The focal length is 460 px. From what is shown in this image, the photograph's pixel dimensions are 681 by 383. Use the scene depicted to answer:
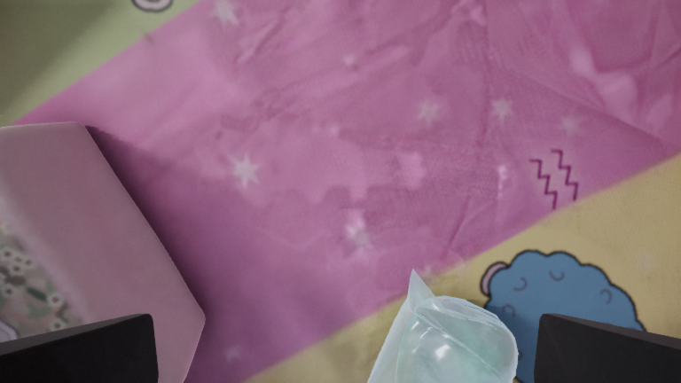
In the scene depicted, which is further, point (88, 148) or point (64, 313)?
point (88, 148)

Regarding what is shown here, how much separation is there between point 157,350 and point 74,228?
0.04m

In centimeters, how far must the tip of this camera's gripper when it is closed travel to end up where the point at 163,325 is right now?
8.8

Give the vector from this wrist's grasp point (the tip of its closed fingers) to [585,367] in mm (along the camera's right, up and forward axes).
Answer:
(35, 3, -17)

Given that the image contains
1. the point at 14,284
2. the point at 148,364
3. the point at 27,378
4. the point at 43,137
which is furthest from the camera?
the point at 43,137

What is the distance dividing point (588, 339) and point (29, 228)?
0.406 ft

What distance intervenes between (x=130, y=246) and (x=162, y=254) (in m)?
0.01

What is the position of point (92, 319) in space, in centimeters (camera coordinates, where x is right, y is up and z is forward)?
(-6.5, -3.4, 12.0)

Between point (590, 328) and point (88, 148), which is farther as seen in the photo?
point (88, 148)

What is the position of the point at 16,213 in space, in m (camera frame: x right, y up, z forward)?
(-0.080, -0.005, 0.113)

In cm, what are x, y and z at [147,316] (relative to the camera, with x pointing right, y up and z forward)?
(-3.4, -2.2, 8.1)

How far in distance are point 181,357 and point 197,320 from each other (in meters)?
0.03

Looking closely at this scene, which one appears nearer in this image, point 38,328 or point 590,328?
point 590,328

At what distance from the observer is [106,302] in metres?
0.13

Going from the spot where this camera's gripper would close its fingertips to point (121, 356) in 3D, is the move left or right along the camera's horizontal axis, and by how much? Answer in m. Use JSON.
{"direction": "left", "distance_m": 0.035}

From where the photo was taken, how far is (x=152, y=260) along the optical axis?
0.16m

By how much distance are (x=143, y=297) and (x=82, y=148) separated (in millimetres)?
53

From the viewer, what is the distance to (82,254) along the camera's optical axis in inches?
5.08

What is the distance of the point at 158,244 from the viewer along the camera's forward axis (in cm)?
16.9

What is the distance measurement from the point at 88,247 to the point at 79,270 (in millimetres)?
11

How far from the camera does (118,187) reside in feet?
0.53

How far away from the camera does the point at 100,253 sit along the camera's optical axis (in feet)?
0.46

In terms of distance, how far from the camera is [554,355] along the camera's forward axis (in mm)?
78

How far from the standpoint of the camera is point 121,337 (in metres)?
0.07

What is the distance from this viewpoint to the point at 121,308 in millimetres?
135

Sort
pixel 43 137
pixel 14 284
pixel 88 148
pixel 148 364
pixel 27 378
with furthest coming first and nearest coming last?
pixel 88 148, pixel 43 137, pixel 14 284, pixel 148 364, pixel 27 378

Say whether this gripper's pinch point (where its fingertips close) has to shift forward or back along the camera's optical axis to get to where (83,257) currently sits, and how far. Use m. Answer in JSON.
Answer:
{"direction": "forward", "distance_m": 0.044}
